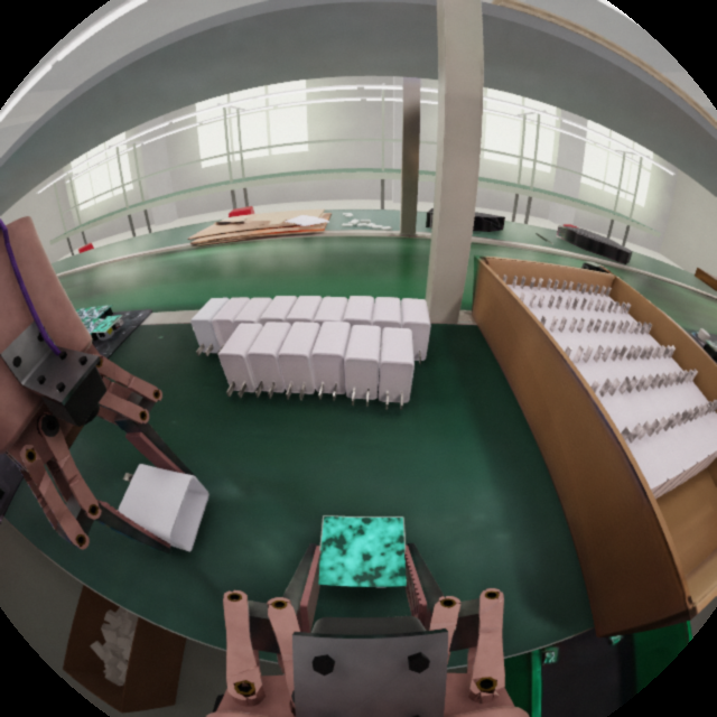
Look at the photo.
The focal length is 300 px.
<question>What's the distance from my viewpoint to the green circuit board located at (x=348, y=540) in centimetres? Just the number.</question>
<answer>14.6</answer>
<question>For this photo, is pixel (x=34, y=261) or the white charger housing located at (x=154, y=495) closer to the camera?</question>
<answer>pixel (x=34, y=261)</answer>
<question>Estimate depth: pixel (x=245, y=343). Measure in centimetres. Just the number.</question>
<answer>26.3</answer>
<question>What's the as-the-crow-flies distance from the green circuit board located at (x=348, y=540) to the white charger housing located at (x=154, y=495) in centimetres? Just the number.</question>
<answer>12.8</answer>
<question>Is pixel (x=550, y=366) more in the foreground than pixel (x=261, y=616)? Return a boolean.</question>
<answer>false</answer>
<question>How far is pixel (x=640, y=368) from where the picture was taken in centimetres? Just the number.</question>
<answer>21.6</answer>
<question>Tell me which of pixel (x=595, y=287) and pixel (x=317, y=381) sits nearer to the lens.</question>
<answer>pixel (x=317, y=381)</answer>
